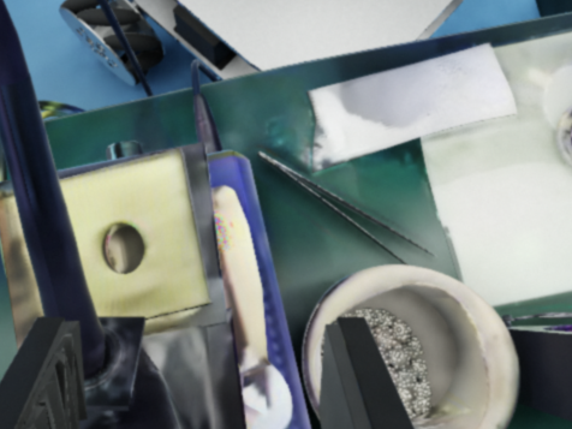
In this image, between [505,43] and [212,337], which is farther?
[505,43]

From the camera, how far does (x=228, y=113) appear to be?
14.91 inches

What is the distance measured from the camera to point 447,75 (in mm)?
388

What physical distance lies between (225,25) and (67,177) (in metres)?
0.620

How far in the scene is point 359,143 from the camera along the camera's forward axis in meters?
0.379

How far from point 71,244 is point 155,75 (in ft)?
3.348

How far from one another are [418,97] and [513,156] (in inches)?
2.64

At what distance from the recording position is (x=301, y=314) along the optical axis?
364mm

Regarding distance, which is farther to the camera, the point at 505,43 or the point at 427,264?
the point at 505,43

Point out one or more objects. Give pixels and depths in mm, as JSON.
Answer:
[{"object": "beige cup", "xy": [477, 416], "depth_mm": 313}, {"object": "white paper sheet", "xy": [439, 96], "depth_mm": 386}, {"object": "dark soldering iron", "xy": [55, 239], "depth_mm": 170}]

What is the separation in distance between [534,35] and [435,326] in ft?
0.631

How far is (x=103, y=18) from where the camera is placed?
0.947 metres

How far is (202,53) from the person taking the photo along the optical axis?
977 mm

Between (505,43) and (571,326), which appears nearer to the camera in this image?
(571,326)

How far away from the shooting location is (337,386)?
130 millimetres

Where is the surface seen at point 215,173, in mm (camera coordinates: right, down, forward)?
(-33, -19, 283)

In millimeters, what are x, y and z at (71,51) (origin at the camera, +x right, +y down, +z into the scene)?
(-409, -313, 1137)

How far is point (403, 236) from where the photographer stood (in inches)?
14.49
